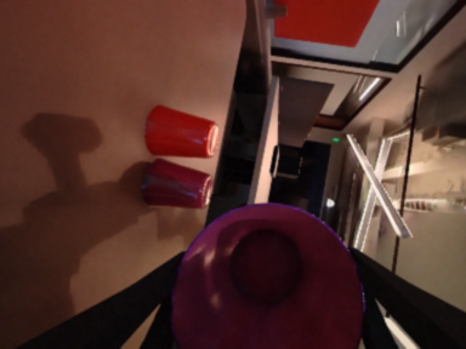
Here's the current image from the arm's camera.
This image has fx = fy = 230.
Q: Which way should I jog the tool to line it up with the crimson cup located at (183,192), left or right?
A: left
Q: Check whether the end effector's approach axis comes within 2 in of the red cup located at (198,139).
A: Nope
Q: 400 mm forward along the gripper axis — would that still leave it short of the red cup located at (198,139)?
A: Nope
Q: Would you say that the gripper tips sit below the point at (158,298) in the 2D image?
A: Nope
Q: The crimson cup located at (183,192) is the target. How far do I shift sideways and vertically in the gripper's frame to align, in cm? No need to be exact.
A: 12 left; 7 down
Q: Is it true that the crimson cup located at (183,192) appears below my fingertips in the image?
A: Nope
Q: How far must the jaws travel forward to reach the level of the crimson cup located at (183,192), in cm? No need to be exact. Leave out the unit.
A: 20
